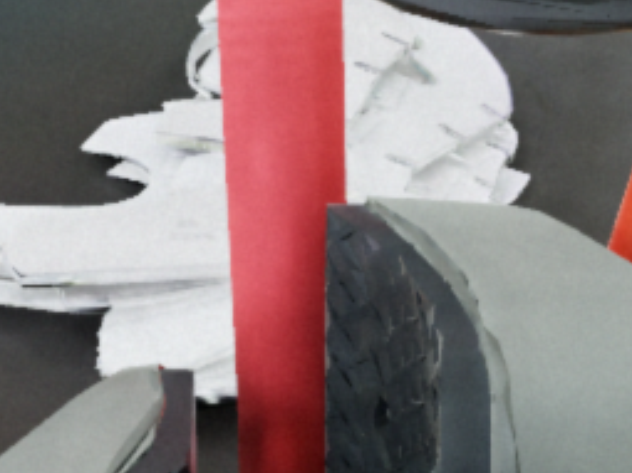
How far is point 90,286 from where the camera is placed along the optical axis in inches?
17.80

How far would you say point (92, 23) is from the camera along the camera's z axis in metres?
0.622

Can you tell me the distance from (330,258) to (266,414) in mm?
26

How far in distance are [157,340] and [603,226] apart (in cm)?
17.3

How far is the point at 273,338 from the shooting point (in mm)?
126

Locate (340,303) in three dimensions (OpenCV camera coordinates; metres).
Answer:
(0.001, 0.004, 0.108)

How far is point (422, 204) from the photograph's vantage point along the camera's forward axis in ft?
0.348

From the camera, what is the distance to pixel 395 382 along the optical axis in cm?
10.3

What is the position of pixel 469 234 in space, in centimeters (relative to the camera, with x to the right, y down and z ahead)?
(0.9, 0.0, 10.1)

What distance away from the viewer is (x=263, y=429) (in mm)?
130

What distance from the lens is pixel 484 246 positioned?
100 millimetres

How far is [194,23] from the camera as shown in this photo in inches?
25.03

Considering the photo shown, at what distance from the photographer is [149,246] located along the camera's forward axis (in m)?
0.454

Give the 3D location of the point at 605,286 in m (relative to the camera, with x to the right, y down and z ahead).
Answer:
(0.016, 0.003, 0.097)
